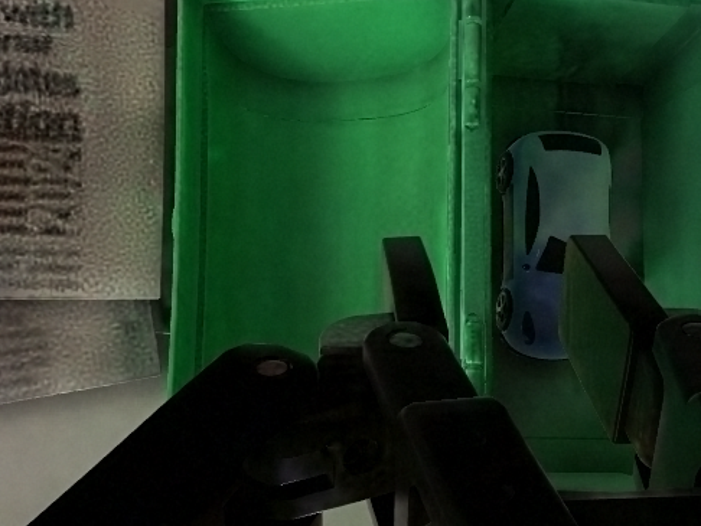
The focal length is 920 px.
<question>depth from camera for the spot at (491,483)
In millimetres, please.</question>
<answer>88 millimetres</answer>
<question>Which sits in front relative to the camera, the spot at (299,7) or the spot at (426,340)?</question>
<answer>the spot at (426,340)</answer>
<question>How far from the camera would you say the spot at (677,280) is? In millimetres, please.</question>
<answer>267 millimetres</answer>
